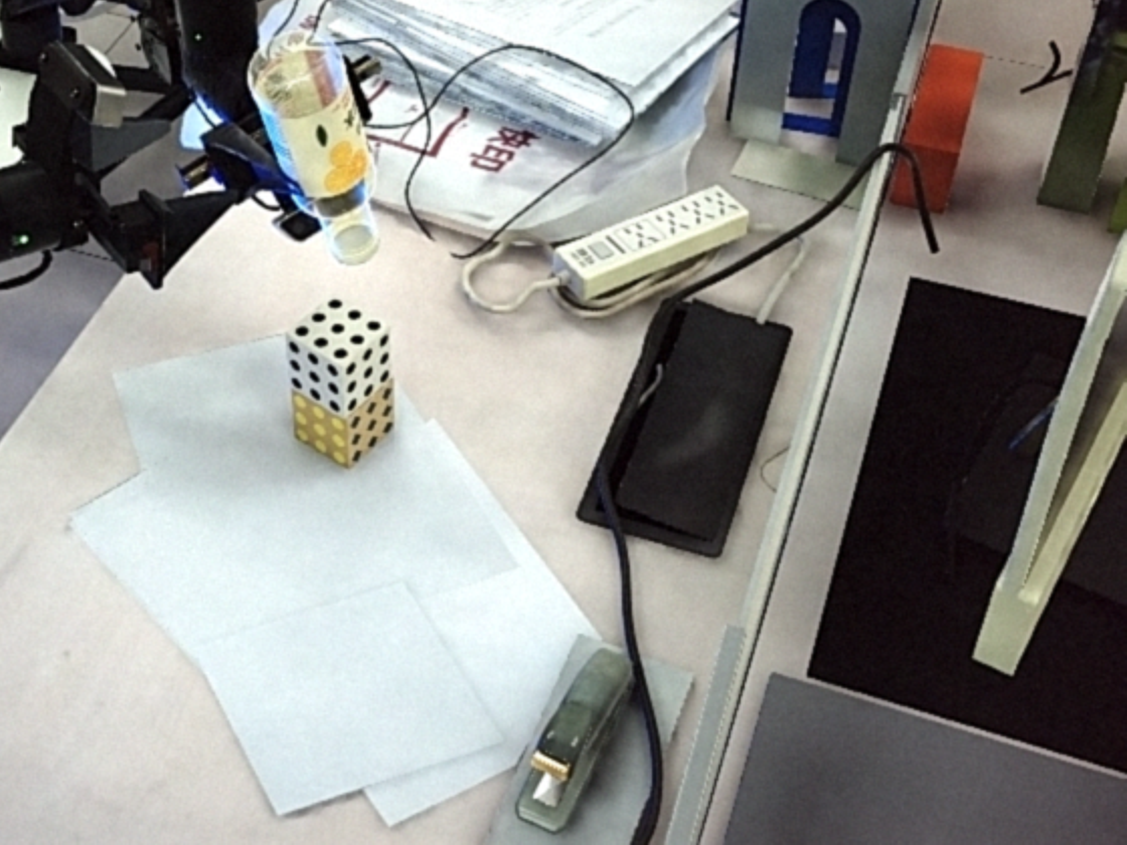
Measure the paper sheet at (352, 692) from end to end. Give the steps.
Actual size ≈ 16.0 cm
Endpoints: (234, 732), (452, 659)
Apparent size = √((452 - 234)² + (732 - 659)²) = 230 px
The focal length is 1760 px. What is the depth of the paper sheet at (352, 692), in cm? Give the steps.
Distance from the camera = focal length · actual size / apparent size = 1760 · 16.0 / 230 = 122.4 cm
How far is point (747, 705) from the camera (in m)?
1.20
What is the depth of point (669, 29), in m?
1.66
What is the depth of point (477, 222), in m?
1.56
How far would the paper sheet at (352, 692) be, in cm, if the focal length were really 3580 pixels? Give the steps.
Distance from the camera = focal length · actual size / apparent size = 3580 · 16.0 / 230 = 249.0 cm
